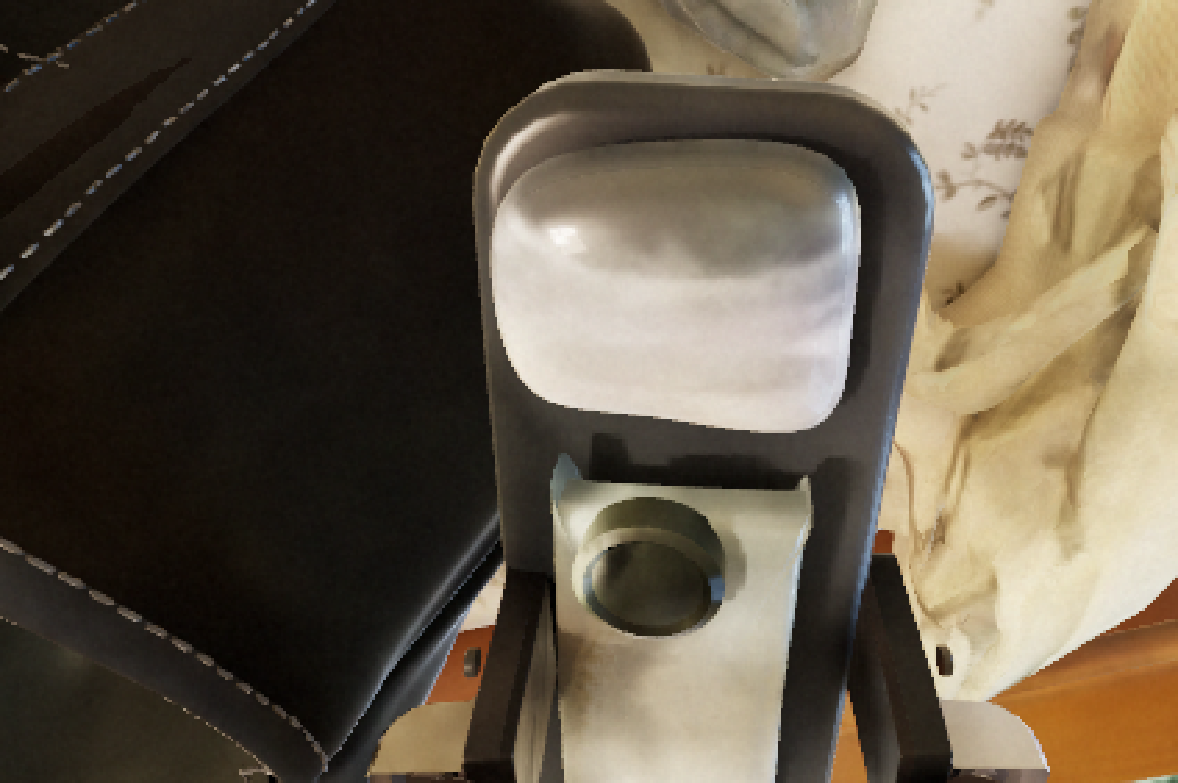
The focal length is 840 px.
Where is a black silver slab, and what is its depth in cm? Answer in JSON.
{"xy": [682, 279], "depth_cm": 9.1}
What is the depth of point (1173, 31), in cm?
25.9
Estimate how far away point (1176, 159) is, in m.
0.221
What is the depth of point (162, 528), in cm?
13.6
